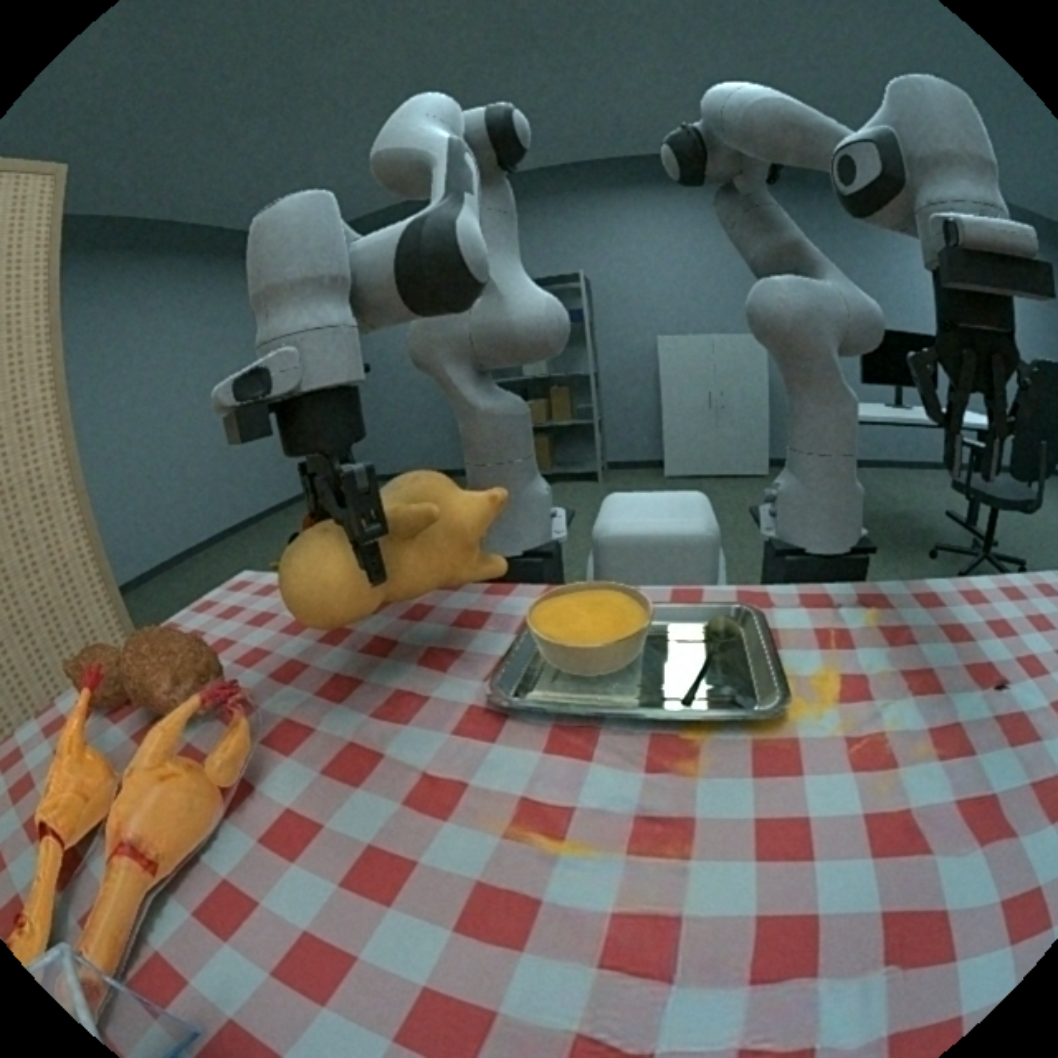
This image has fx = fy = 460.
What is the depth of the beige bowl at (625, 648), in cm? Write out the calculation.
Actual span ≈ 10.4 cm
Edges: (529, 629), (649, 629)
Span in pixels = 649 − 529 = 120 px
Depth = focal length × actual span / span in pixels = 460 × 10.4 / 120 = 39.9 cm
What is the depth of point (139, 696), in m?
0.33
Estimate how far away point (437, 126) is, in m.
0.39
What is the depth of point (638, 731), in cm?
33.6
